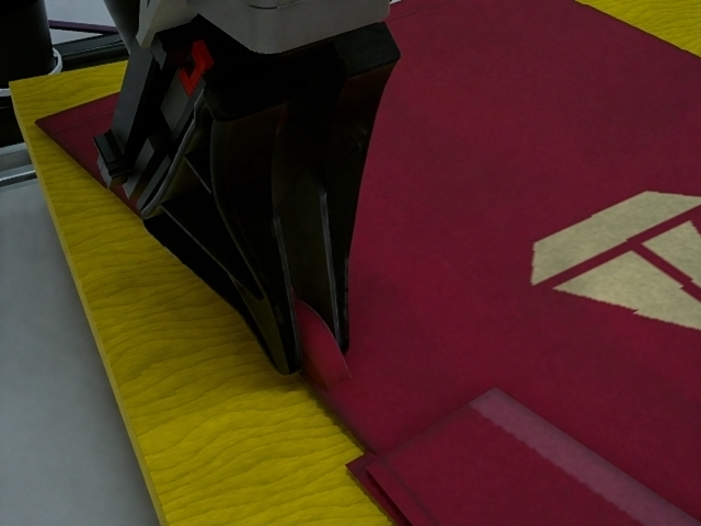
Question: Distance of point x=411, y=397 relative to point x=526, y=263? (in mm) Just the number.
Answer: 92

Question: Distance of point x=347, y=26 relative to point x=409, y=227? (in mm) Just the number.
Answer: 197

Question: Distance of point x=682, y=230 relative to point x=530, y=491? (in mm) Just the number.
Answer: 168

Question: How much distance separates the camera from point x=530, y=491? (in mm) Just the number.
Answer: 333

